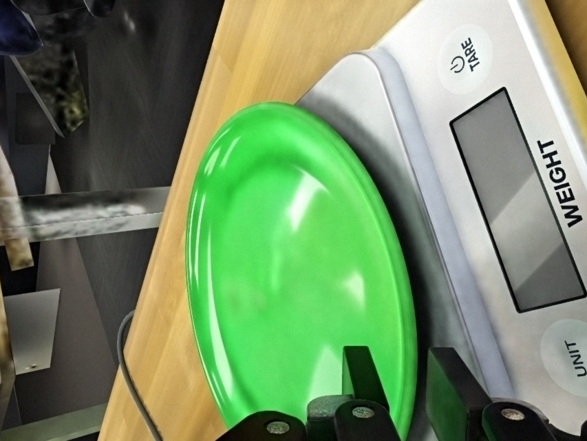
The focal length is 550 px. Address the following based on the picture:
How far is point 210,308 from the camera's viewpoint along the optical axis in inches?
12.08

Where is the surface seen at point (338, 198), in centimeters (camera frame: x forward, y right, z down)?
(20.8, 1.7, -0.8)

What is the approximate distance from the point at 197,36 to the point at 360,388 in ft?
6.564

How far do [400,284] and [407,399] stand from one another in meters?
0.037

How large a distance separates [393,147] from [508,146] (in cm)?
3.9

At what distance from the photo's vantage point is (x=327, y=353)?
0.717ft

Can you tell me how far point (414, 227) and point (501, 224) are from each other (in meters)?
0.028

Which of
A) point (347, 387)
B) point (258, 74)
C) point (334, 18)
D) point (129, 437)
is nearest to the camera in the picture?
point (347, 387)

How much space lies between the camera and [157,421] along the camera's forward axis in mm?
498

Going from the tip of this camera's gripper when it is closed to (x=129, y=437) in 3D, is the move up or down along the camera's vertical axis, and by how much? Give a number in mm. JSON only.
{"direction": "down", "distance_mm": 182}

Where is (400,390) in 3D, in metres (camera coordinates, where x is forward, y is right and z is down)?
(0.177, 0.035, 0.055)

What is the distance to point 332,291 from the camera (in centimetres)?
21.3

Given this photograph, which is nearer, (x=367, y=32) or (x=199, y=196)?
(x=367, y=32)

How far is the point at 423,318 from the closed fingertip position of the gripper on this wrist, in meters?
0.027

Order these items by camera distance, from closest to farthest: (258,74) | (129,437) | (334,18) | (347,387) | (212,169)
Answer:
(347,387), (334,18), (212,169), (258,74), (129,437)

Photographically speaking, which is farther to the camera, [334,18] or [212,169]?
[212,169]

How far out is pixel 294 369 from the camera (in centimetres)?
23.8

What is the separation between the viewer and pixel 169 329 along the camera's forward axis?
17.81 inches

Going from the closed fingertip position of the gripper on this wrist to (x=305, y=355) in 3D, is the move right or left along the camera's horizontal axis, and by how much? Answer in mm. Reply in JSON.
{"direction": "left", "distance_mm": 26}

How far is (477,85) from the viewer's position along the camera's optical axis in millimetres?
167

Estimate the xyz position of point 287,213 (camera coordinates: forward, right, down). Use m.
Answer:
(0.234, -0.002, -0.003)

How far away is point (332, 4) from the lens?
249 mm

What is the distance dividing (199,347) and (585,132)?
228 mm

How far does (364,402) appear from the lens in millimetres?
120

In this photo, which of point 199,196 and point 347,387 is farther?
point 199,196

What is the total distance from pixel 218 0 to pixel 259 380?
1.769 m

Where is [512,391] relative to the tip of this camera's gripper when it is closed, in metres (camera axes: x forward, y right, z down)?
(0.003, 0.035, 0.005)
